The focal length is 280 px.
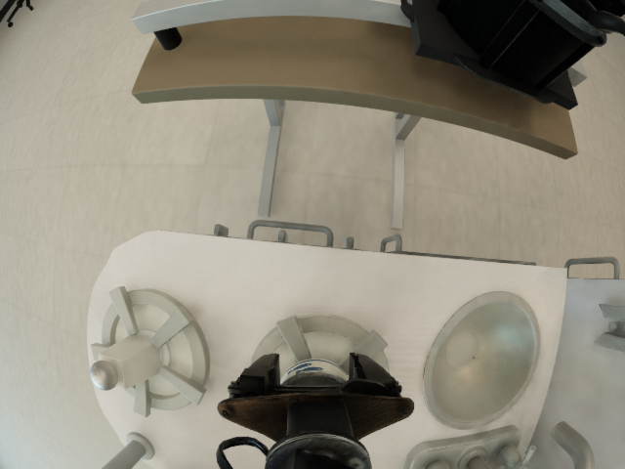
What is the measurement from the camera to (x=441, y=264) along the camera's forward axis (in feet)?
0.816

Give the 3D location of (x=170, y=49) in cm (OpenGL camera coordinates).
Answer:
(-11.7, 15.3, -17.5)

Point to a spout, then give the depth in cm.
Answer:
(560,430), 12.8 cm

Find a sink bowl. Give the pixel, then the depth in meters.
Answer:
(503,351), 0.277 meters

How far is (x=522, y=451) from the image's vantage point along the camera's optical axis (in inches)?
8.75

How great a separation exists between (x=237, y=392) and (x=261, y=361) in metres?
0.033

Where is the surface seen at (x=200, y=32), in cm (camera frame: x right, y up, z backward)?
(-9.3, 16.8, -17.8)

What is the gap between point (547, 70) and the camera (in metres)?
0.105

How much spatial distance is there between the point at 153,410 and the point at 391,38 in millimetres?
424

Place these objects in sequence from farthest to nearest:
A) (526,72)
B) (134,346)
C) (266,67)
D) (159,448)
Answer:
(159,448) > (134,346) > (266,67) > (526,72)

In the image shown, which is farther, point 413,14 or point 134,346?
point 134,346

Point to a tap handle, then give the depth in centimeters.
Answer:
(504, 454), 19.8 centimeters

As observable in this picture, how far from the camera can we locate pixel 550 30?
7.6cm

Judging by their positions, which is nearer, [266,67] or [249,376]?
[249,376]

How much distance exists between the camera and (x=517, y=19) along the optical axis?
81 millimetres

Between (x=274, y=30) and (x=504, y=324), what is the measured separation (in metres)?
0.391

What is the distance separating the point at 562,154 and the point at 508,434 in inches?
12.33

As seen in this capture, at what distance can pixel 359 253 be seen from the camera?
0.818 ft

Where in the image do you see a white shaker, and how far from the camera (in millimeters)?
(141, 364), 197 millimeters

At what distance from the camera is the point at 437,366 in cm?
28.5

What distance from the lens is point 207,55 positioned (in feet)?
0.576
